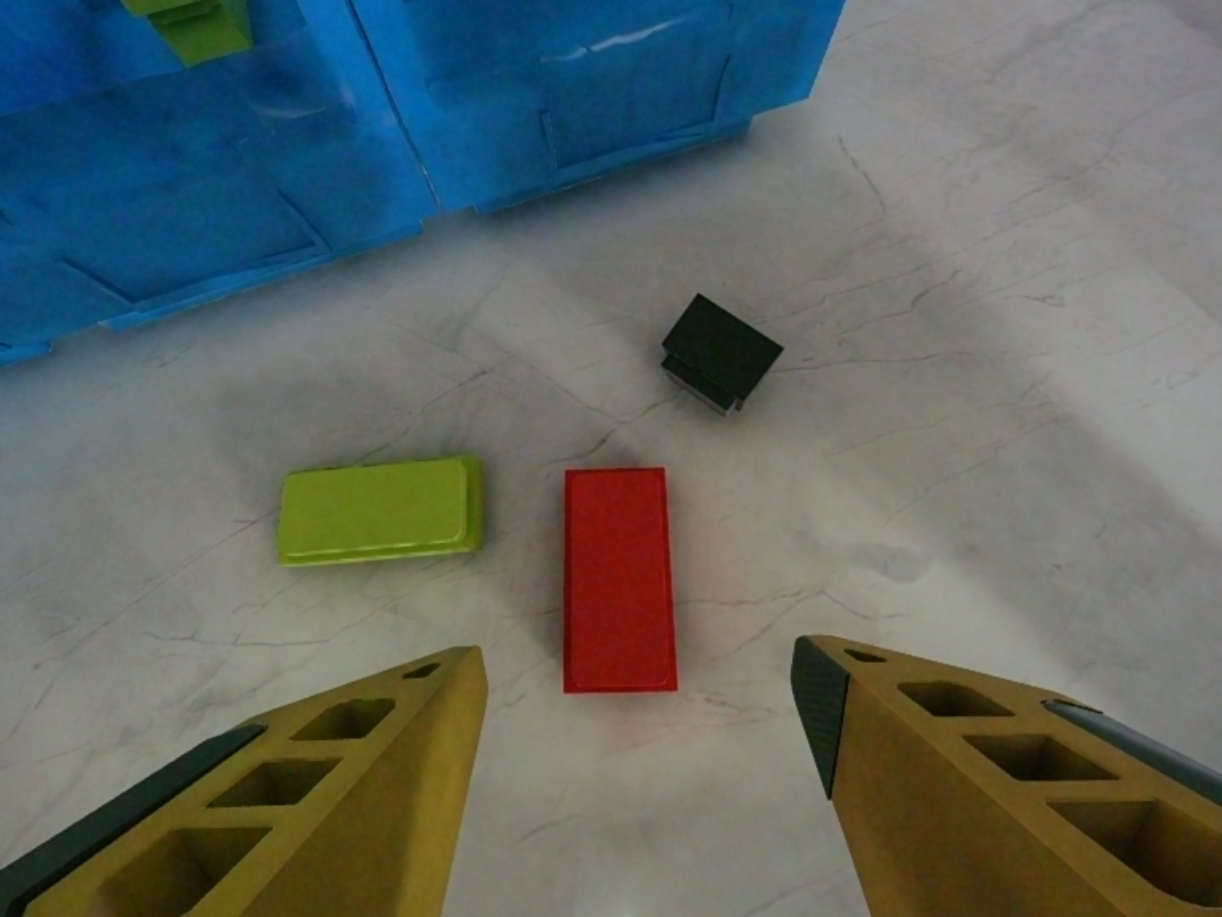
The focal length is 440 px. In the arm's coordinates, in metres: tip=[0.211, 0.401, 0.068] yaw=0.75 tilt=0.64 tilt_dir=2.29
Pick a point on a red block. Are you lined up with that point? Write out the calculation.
Red block: pixel (608, 588)
Spot straight below the gripper: (632, 645)
Offset right in the image: about -0.005 m
Offset up in the image: about 0.015 m
Image right, in the arm's axes = (cos(yaw), sin(yaw)) = (cos(0.75), sin(0.75)) = (0.732, 0.682)
Image up, in the arm's axes = (-sin(yaw), cos(yaw)) = (-0.682, 0.732)
Move = offset right * image right + offset up * image up = -0.005 * (0.732, 0.682) + 0.015 * (-0.682, 0.732) = (-0.014, 0.008) m
Goal = tip + move = (0.211, 0.401) + (-0.014, 0.008) = (0.197, 0.409) m
Length of the move = sqrt((-0.014)^2 + 0.008^2) = 0.016 m
Lined up (within 0.02 m)? 0.016 < 0.02, so yes
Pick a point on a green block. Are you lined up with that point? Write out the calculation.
Green block: pixel (404, 527)
Spot straight below the gripper: (632, 645)
Offset right in the image: about -0.070 m
Offset up in the image: about 0.035 m
Image right, in the arm's axes = (cos(yaw), sin(yaw)) = (cos(0.75), sin(0.75)) = (0.732, 0.682)
Image up, in the arm's axes = (-sin(yaw), cos(yaw)) = (-0.682, 0.732)
Move = offset right * image right + offset up * image up = -0.070 * (0.732, 0.682) + 0.035 * (-0.682, 0.732) = (-0.075, -0.022) m
Goal = tip + move = (0.211, 0.401) + (-0.075, -0.022) = (0.136, 0.379) m
Length of the move = sqrt((-0.075)^2 + (-0.022)^2) = 0.078 m
Lined up (within 0.02 m)? 0.078 >= 0.02, so no
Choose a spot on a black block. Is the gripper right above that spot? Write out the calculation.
Black block: pixel (724, 343)
Spot straight below the gripper: (632, 645)
Offset right in the image: about 0.032 m
Offset up in the image: about 0.085 m
Image right, in the arm's axes = (cos(yaw), sin(yaw)) = (cos(0.75), sin(0.75)) = (0.732, 0.682)
Image up, in the arm's axes = (-sin(yaw), cos(yaw)) = (-0.682, 0.732)
Move = offset right * image right + offset up * image up = 0.032 * (0.732, 0.682) + 0.085 * (-0.682, 0.732) = (-0.035, 0.084) m
Goal = tip + move = (0.211, 0.401) + (-0.035, 0.084) = (0.176, 0.485) m
Length of the move = sqrt((-0.035)^2 + 0.084^2) = 0.091 m
Lined up (within 0.02 m)? 0.091 >= 0.02, so no
